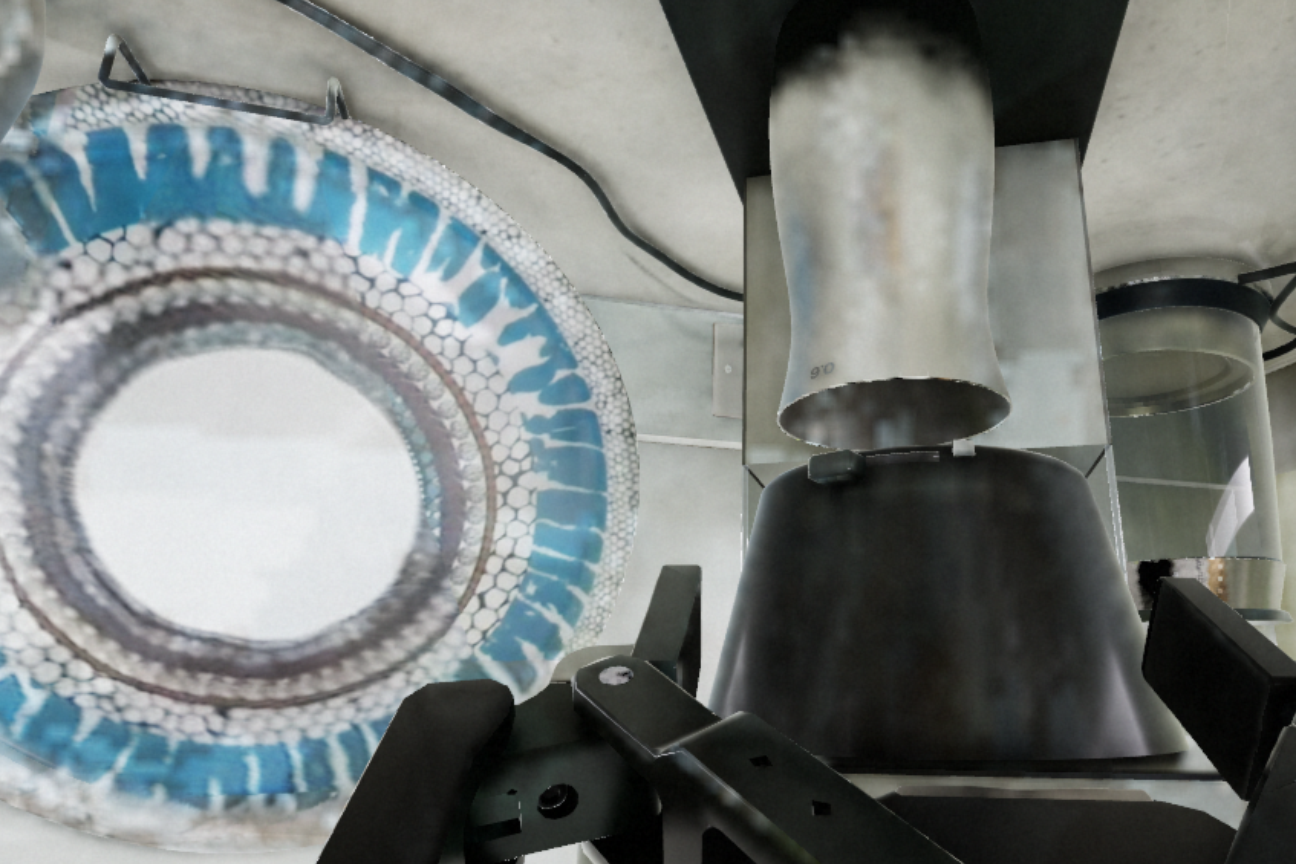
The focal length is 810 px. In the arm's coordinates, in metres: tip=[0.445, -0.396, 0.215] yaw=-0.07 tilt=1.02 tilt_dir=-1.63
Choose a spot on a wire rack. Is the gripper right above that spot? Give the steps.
Wire rack: pixel (337, 101)
Spot straight below the gripper: above the picture
Offset right in the picture ≈ -0.239 m
Offset up in the picture ≈ -0.180 m
Picture right, in the arm's axes = (cos(yaw), sin(yaw)) = (cos(-0.07), sin(-0.07)) = (0.998, -0.070)
Picture up, in the arm's axes = (-sin(yaw), cos(yaw)) = (0.070, 0.998)
Move = offset right · picture right + offset up · picture up = -0.239 · (0.998, -0.070) + (-0.180) · (0.070, 0.998) = (-0.251, -0.163) m
Target = tip + move = (0.445, -0.396) + (-0.251, -0.163) = (0.194, -0.559) m
Distance to move = √((-0.251)² + (-0.163)²) = 0.299 m
Lined up (within 0.02 m)? 0.299 ≥ 0.02, so no
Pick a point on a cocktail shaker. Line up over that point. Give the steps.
Cocktail shaker: pixel (908, 176)
Spot straight below the gripper: above the picture
Offset right in the picture ≈ 0.019 m
Offset up in the picture ≈ -0.066 m
Picture right, in the arm's axes = (cos(yaw), sin(yaw)) = (cos(-0.07), sin(-0.07)) = (0.998, -0.070)
Picture up, in the arm's axes = (-sin(yaw), cos(yaw)) = (0.070, 0.998)
Move = offset right · picture right + offset up · picture up = 0.019 · (0.998, -0.070) + (-0.066) · (0.070, 0.998) = (0.014, -0.067) m
Target = tip + move = (0.445, -0.396) + (0.014, -0.067) = (0.459, -0.463) m
Distance to move = √(0.014² + (-0.067)²) = 0.068 m
Lined up to begin with (within 0.02 m)? 0.068 ≥ 0.02, so no
